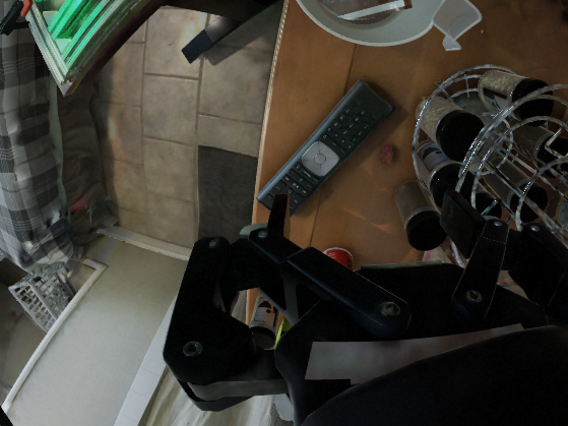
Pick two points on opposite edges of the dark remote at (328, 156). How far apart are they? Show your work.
Real size ~ 4.8 cm
Edge pixels: (308, 138), (339, 166)
Apparent size = sqrt((339 - 308)**2 + (166 - 138)**2) = 42 px
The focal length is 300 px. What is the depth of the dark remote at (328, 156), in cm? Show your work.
Depth = focal length * real size / apparent size = 300 * 4.8 / 42 = 34.3 cm
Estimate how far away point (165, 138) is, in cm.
128.4
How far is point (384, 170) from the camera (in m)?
0.364
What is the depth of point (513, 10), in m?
0.266
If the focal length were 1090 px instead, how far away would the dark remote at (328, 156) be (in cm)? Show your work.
Depth = focal length * real size / apparent size = 1090 * 4.8 / 42 = 124.6 cm
